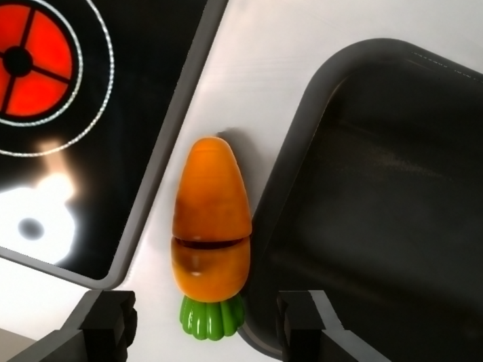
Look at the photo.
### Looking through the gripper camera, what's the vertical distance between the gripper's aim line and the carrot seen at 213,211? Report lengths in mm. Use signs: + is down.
-24

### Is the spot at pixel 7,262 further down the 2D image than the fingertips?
no

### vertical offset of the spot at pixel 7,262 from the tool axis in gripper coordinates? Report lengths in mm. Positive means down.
18

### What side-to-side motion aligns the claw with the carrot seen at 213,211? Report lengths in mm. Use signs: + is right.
2

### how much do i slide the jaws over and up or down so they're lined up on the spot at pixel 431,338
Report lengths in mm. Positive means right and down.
160, 105

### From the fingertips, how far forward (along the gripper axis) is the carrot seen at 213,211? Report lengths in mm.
22

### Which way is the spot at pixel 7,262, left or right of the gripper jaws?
left

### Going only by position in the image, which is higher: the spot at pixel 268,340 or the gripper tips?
the gripper tips

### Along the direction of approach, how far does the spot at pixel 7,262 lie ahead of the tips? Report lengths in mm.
49

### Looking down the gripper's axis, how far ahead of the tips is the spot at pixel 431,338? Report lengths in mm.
81

